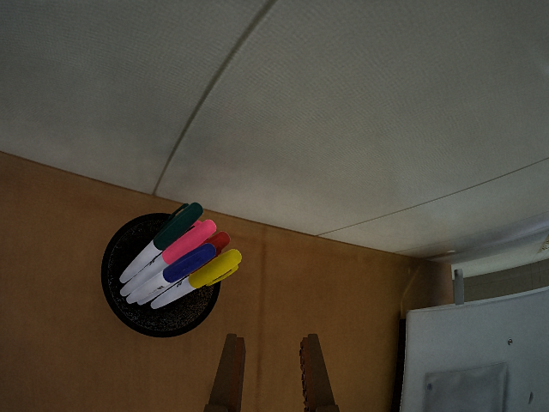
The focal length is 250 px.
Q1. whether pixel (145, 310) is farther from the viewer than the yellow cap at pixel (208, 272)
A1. Yep

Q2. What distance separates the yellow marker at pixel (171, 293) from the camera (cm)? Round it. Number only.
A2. 20

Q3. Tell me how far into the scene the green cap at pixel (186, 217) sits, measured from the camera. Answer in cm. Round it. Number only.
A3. 16

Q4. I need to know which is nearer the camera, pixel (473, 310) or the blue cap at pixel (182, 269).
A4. blue cap at pixel (182, 269)

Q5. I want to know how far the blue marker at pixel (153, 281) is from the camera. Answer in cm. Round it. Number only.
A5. 18

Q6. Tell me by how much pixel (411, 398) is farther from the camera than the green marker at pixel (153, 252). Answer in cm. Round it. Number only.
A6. 18

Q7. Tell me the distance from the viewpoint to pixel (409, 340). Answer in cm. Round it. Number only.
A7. 42

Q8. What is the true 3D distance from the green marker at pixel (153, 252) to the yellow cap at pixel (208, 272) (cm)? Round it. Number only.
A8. 5

